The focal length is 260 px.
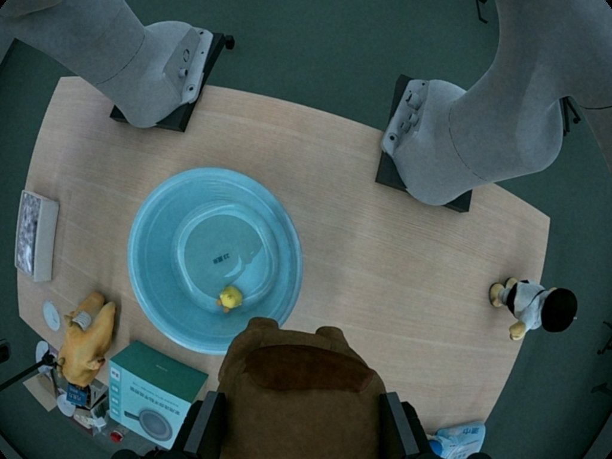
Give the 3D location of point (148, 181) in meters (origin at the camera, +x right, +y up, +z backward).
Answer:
(-0.274, 0.083, -0.390)

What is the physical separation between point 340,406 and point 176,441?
0.068 meters

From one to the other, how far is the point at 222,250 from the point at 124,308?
23.8cm

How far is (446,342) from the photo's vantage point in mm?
406

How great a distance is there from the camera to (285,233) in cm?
31.0

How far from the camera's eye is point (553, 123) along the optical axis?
138 mm

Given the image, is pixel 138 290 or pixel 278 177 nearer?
pixel 138 290

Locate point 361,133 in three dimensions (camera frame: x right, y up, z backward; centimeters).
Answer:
(9.2, 15.8, -40.1)

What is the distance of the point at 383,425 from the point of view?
0.087 m

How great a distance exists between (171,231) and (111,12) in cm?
32.5

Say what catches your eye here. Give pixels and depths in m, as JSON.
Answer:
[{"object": "teal cardboard box", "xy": [153, 410], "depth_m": 0.297}, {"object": "white box", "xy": [44, 241], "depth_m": 0.356}, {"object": "small yellow toy", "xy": [227, 298], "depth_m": 0.358}, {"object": "mottled rectangular block", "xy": [30, 222], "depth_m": 0.333}, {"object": "yellow animal toy", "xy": [82, 326], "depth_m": 0.294}]

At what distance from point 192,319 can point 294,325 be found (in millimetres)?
161

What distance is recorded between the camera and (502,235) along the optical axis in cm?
41.0

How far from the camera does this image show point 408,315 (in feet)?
1.325

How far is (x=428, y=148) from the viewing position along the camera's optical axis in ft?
0.948

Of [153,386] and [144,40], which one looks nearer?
[144,40]

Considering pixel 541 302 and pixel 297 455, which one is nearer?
pixel 297 455

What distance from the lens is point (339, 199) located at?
0.400 m
